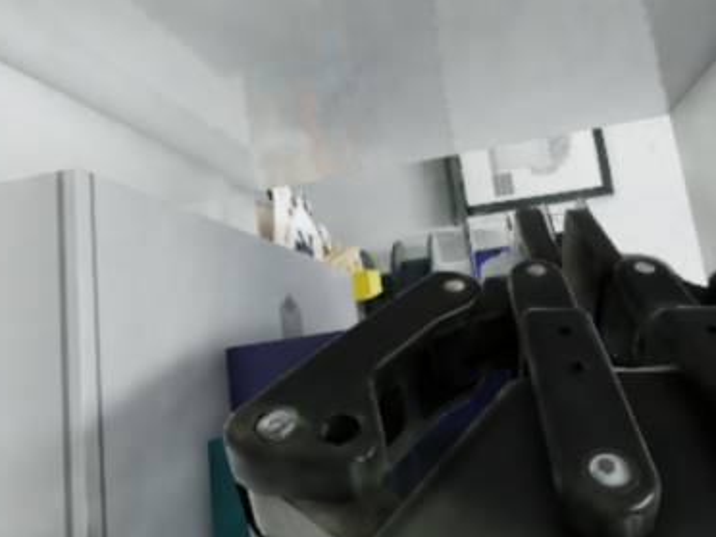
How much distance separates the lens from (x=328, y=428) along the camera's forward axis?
3.15 inches

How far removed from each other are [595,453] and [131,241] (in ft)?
0.380

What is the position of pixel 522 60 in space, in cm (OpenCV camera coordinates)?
(7.5, -9.5, 22.6)

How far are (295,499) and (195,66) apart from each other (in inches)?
7.18

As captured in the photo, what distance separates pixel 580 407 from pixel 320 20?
16.5 centimetres

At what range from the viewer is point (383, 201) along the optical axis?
120.3 centimetres

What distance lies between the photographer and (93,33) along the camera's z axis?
18.8 cm

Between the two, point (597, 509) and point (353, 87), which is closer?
point (597, 509)

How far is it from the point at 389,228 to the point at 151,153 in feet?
3.067

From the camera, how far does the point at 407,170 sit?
1.195 m

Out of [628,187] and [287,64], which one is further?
[628,187]

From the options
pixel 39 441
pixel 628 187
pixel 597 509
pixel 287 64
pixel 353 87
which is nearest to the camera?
pixel 597 509

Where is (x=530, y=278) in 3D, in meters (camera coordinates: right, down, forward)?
(0.037, 0.002, 0.108)

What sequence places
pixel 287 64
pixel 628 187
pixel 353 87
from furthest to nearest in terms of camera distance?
pixel 628 187 → pixel 353 87 → pixel 287 64

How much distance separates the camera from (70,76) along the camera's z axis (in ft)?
0.701

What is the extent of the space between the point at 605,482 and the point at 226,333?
134mm

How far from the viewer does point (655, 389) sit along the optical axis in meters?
0.078

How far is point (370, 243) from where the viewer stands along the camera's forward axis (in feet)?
3.945

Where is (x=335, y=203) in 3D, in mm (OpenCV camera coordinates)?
(-41, -155, 1235)

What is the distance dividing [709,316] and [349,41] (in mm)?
166

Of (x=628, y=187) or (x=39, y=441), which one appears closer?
(x=39, y=441)

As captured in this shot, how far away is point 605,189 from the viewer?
3.452 feet

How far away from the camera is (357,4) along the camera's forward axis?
0.179 meters
